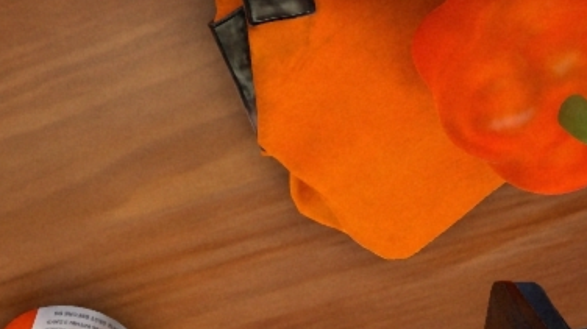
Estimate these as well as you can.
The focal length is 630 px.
how much further does the gripper need to advance to be level with the orange-red bell pepper at (x=559, y=120)
Report lengths in cm. Digits only.
=> 2.6
Before grasping the orange-red bell pepper at (x=559, y=120), should you move the gripper right? Reply YES or NO.
=> YES
